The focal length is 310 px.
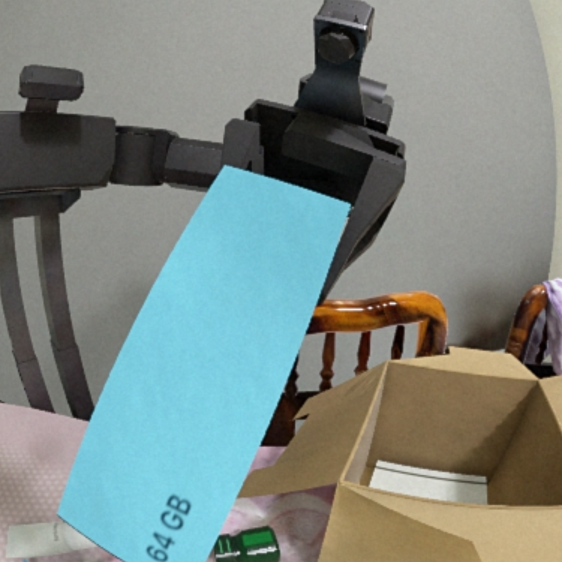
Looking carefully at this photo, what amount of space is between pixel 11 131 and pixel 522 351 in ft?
3.172

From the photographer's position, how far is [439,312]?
1.526 feet

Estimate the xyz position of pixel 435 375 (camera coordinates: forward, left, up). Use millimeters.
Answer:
(323, -180, -112)

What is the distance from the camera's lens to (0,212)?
36.8cm

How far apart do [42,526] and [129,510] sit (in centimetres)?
32.5

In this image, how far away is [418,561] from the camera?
16.6 cm

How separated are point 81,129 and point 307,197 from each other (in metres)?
0.437

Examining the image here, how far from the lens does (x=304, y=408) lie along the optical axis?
382mm

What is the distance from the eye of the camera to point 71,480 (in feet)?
0.269

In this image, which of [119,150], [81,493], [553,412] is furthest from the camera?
[119,150]

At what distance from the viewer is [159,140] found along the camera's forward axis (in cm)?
46.1

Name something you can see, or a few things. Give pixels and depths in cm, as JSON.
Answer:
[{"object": "large brown cardboard box", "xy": [447, 397], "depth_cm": 32.1}, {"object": "green jar", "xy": [248, 555], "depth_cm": 22.6}, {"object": "light blue phone box", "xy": [246, 303], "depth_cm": 10.9}]

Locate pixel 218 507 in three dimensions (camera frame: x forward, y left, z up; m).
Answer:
(0.083, 0.020, -0.076)

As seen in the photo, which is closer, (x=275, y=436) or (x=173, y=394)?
(x=173, y=394)

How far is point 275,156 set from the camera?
0.675 feet

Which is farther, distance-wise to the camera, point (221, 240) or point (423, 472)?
point (423, 472)

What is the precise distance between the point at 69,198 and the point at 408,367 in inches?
22.69

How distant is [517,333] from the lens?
0.505 m
